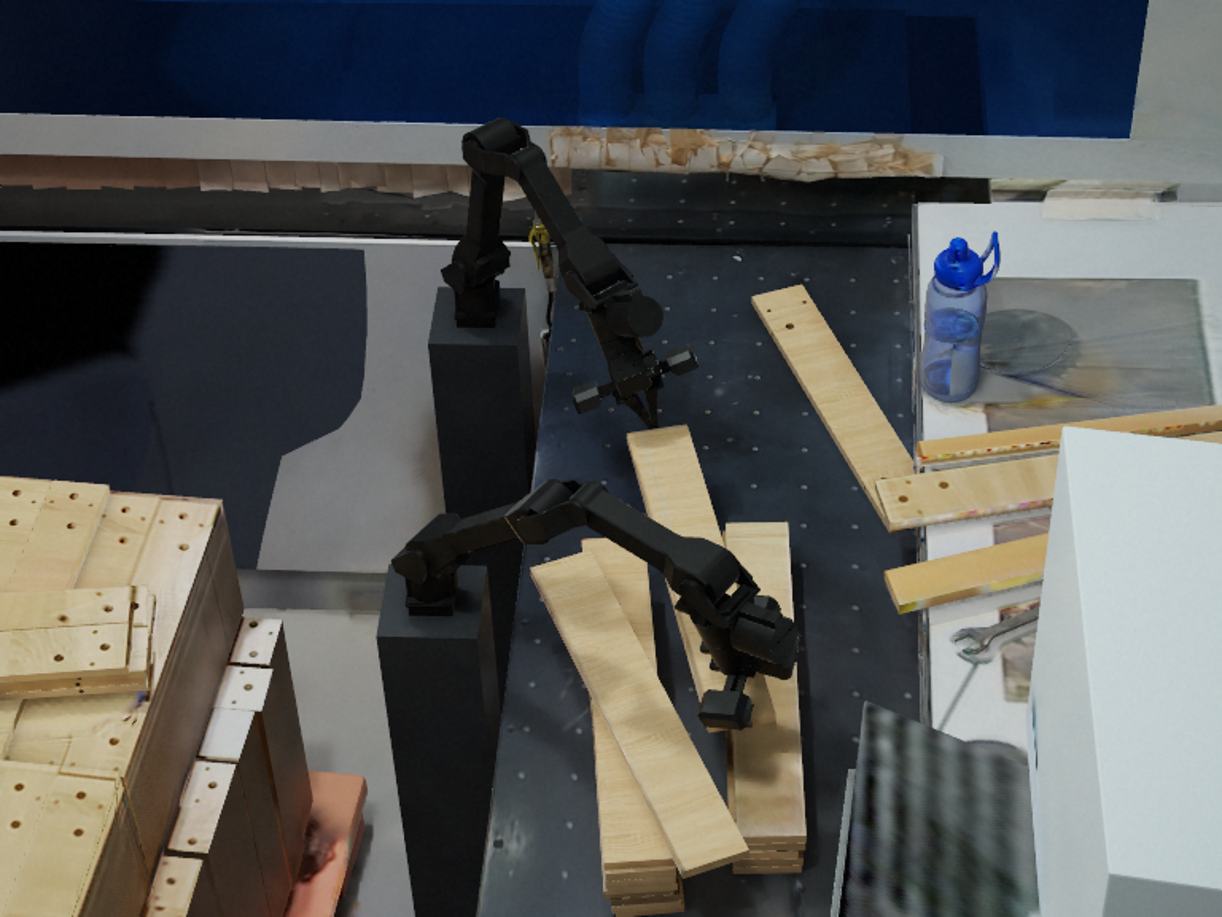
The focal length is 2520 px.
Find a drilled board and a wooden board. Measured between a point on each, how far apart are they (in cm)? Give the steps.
Drilled board: pixel (979, 483), depth: about 360.5 cm
Wooden board: pixel (621, 686), depth: about 333.0 cm
Difference across the image: about 57.9 cm
Depth difference = 360.5 - 333.0 = 27.5 cm
Distance = sqrt(difference across the image^2 + depth difference^2) = sqrt(57.9^2 + 27.5^2) = 64.1 cm
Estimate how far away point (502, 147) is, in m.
3.634
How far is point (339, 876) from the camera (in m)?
4.290
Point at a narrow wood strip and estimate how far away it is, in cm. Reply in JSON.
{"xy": [1007, 446], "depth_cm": 365.5}
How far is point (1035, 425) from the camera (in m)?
3.714
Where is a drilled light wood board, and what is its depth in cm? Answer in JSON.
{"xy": [840, 409], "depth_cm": 389.7}
